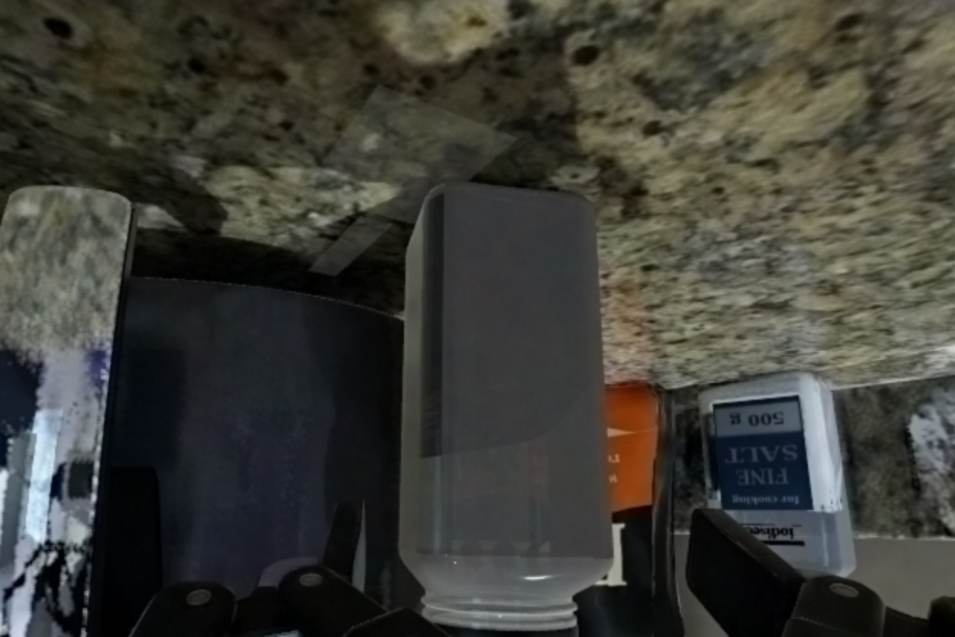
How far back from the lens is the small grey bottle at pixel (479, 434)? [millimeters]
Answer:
That's 176 millimeters.
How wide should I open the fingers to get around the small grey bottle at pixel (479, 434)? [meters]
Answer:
It measures about 0.066 meters.
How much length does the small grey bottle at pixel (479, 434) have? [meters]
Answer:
Somewhere around 0.132 meters.
